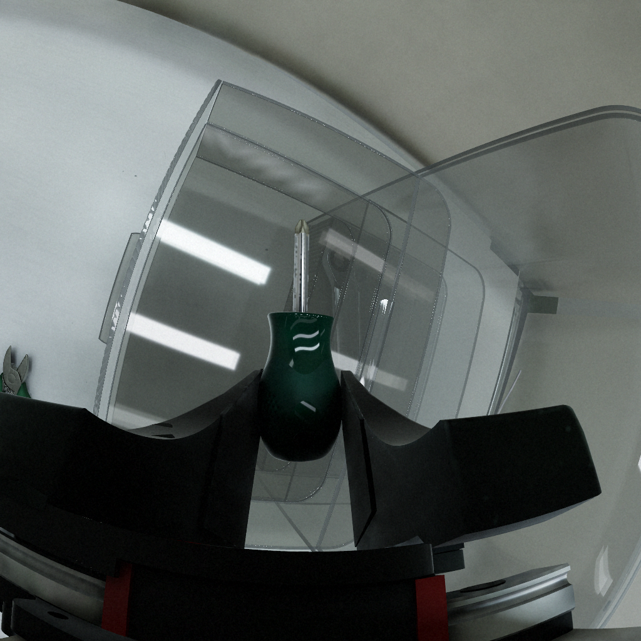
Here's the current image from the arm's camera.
Is the green screwdriver at pixel (297, 345) nearer to the point the photo was taken from than the spot at pixel (220, 432)? (Y/N)
=> N
Range to the spot at pixel (259, 392)? (Unit: m) Round it.
=> about 0.12 metres
Is the distance from the camera to the spot at pixel (355, 136) greater than the distance to the spot at pixel (102, 165)? (Y/N)
=> Y
i need the depth for the spot at pixel (96, 34)
(Unit: m) Round it.
=> about 0.21 metres
How much farther from the viewer is the spot at pixel (9, 255) than the spot at pixel (285, 332)? (Unit: m) Round it.
=> about 0.08 metres
distance from the spot at pixel (355, 136) to the green screwdriver at pixel (297, 345)? (Unit: m) Round it.
=> about 0.35 metres
So how far is the spot at pixel (9, 255) from the spot at pixel (220, 432)? (Unit: m) Round it.
=> about 0.30 metres
